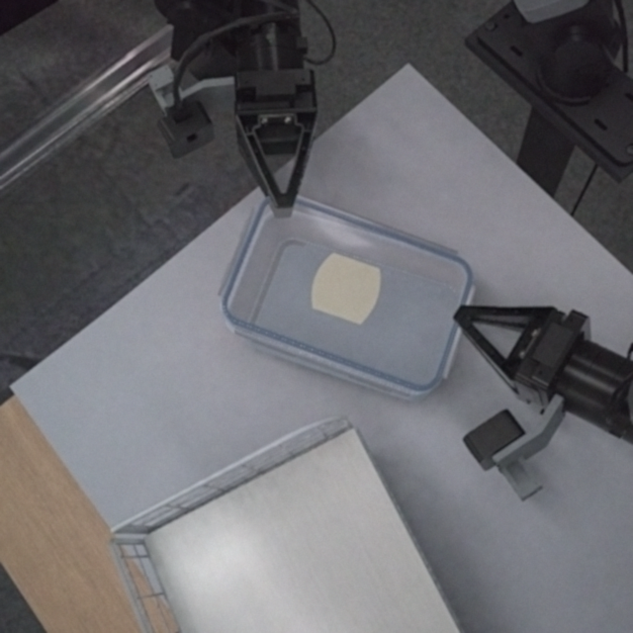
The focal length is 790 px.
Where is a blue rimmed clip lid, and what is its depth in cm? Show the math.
Location: (367, 303)
Edge pixels: (234, 253), (461, 335)
Span in the image = sqrt((461 - 234)^2 + (335 - 253)^2) = 241 px
True span ≈ 19.9 cm
Distance = focal length * true span / span in the image = 790 * 19.9 / 241 = 65.2 cm
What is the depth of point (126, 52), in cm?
159.4
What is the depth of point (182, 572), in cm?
48.8
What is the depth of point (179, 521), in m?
0.497
